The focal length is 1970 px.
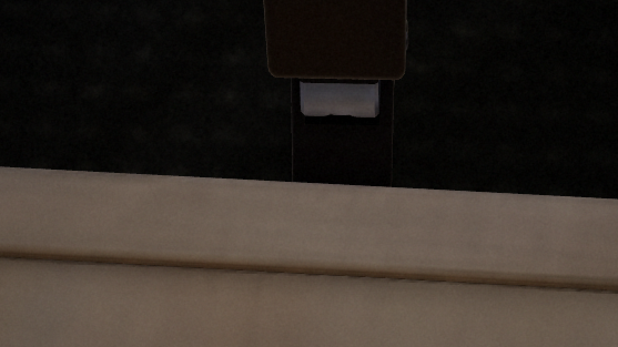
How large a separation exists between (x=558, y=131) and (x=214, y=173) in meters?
0.204

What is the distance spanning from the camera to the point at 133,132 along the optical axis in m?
1.170

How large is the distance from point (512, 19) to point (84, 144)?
0.874 feet

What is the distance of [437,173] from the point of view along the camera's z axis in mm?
1154

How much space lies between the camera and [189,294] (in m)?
0.410

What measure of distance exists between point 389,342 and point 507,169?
2.480ft

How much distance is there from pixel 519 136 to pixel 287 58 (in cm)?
78.4

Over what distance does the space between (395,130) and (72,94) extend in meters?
0.194

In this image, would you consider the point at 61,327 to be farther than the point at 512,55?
No

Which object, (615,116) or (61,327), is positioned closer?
(61,327)

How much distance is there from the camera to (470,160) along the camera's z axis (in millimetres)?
1156

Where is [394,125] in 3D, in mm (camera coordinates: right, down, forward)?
(51, -28, 1165)

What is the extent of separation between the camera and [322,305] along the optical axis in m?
0.408

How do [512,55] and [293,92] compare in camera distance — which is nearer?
[293,92]

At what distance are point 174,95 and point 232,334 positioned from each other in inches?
30.56

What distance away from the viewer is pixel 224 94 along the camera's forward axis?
1.176 metres

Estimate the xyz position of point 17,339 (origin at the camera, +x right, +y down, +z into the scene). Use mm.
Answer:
(-60, 34, 408)

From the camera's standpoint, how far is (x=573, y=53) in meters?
1.176

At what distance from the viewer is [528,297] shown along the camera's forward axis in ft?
1.336

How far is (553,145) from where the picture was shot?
1.157 meters

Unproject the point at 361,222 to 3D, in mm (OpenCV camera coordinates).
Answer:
(11, 10, 410)
